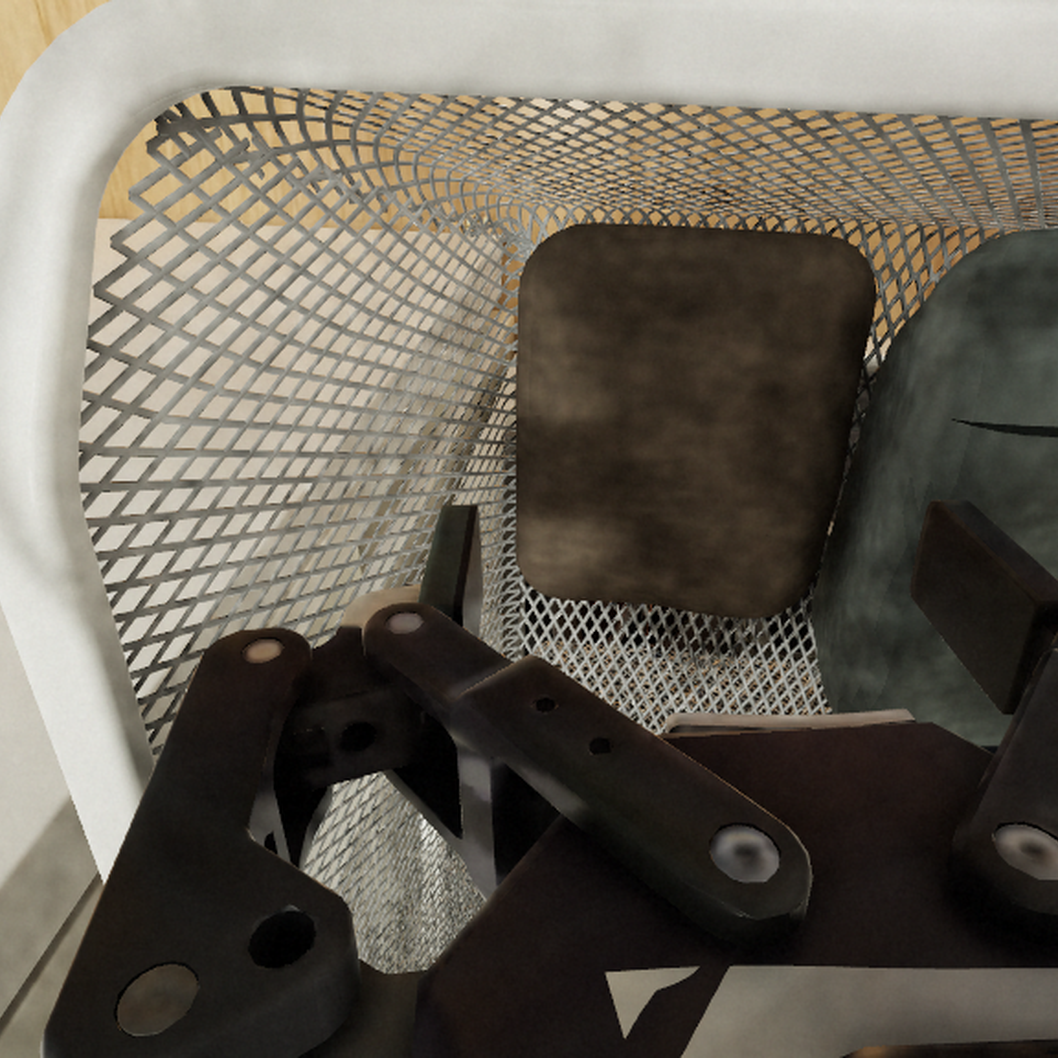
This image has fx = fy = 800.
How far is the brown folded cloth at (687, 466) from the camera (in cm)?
21.4
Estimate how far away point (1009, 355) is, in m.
0.16
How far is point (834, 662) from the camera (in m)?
0.21
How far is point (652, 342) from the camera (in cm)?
19.2
